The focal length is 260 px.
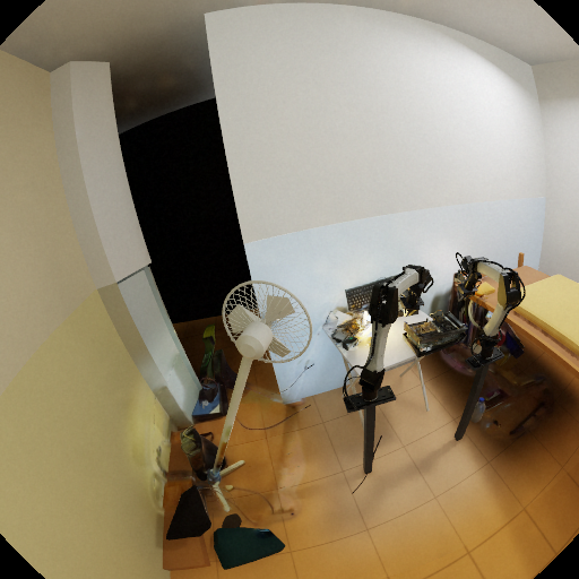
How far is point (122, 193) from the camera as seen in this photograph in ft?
3.981

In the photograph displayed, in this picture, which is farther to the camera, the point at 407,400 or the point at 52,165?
the point at 407,400

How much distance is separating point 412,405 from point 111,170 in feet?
7.949

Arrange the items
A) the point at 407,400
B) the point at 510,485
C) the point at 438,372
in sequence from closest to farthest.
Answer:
1. the point at 510,485
2. the point at 407,400
3. the point at 438,372

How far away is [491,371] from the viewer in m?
1.578

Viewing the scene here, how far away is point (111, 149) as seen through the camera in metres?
1.088

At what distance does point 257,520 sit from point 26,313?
1.504m

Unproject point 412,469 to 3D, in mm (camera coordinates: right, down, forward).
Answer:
(712, 1047, 1143)

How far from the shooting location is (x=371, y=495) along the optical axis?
1.069 meters

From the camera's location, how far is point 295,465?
1355 millimetres

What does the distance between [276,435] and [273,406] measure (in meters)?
0.279

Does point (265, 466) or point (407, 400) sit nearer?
point (265, 466)

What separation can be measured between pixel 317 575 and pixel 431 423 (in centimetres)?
116.4

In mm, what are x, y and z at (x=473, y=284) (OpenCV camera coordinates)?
(881, -24, 1036)

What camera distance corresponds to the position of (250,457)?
1.450m

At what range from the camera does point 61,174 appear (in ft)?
3.006

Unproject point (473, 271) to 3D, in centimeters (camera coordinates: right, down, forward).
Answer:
(84.6, -8.1, 99.2)

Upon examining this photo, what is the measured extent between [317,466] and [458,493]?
0.870 metres

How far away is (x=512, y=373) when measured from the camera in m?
1.468

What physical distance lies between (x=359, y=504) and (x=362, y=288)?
4.180ft

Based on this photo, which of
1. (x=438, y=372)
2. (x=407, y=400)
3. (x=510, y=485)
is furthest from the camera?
(x=438, y=372)

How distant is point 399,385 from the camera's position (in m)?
1.768
